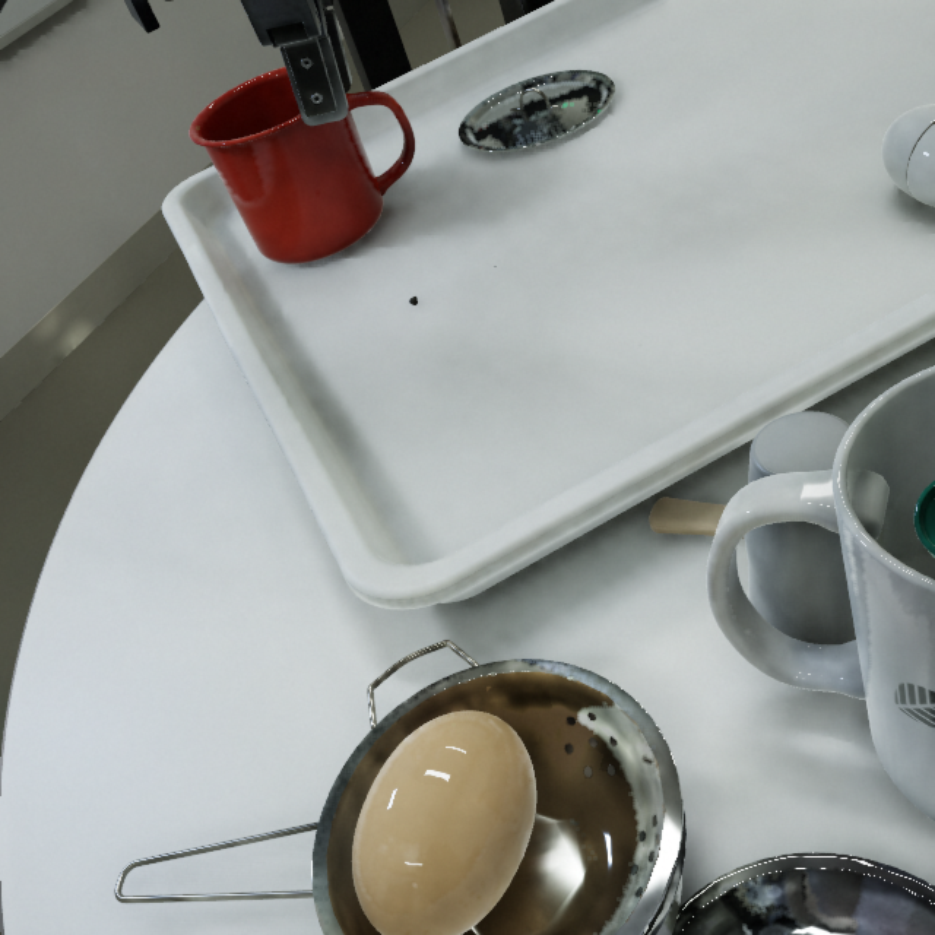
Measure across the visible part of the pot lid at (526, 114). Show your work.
True size ≈ 10.0 cm
Opposite edges: (458, 137), (614, 85)
Size in pixels = sqrt((614 - 458)^2 + (137 - 85)^2) = 164 px
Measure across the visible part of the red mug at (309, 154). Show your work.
True size ≈ 10.7 cm
Opposite edges: (233, 201), (397, 102)
Size in pixels = sqrt((397 - 233)^2 + (201 - 102)^2) = 192 px
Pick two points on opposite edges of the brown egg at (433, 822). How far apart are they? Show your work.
True size ≈ 4.6 cm
Opposite edges: (358, 822), (534, 822)
Size in pixels = 534 - 358 = 176 px
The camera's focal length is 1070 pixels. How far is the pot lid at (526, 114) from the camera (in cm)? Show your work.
Depth = focal length * true size / size in pixels = 1070 * 10.0 / 164 = 65.2 cm
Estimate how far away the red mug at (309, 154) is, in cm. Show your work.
Depth = focal length * true size / size in pixels = 1070 * 10.7 / 192 = 59.6 cm
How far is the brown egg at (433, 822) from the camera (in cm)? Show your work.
Depth = focal length * true size / size in pixels = 1070 * 4.6 / 176 = 28.0 cm
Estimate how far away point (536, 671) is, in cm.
30.5
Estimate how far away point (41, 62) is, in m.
2.17
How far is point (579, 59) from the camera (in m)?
0.71
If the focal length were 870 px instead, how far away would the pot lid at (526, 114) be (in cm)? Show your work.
Depth = focal length * true size / size in pixels = 870 * 10.0 / 164 = 53.0 cm
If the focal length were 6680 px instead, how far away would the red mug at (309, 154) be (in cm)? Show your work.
Depth = focal length * true size / size in pixels = 6680 * 10.7 / 192 = 372.3 cm
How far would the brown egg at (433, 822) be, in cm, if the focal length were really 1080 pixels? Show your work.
Depth = focal length * true size / size in pixels = 1080 * 4.6 / 176 = 28.2 cm
